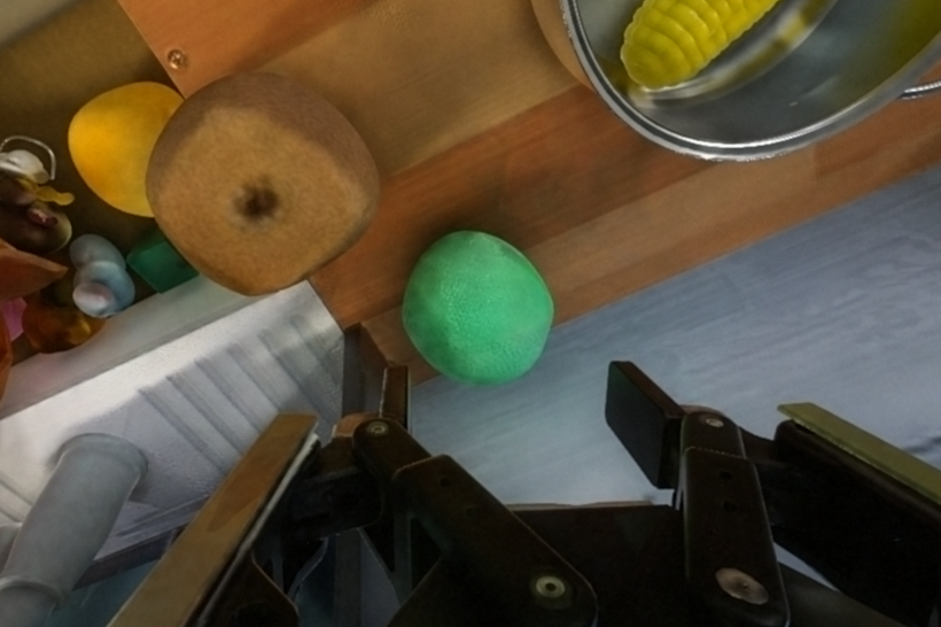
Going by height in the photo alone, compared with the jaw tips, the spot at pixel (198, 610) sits lower.
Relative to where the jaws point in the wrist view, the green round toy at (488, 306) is 0.017 metres up.
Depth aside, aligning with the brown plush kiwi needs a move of 0.072 metres to the left and 0.053 metres up.
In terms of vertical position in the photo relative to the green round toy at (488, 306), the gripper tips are further down.
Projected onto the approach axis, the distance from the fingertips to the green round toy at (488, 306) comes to 0.031 metres.
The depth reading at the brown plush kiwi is 0.166 metres.
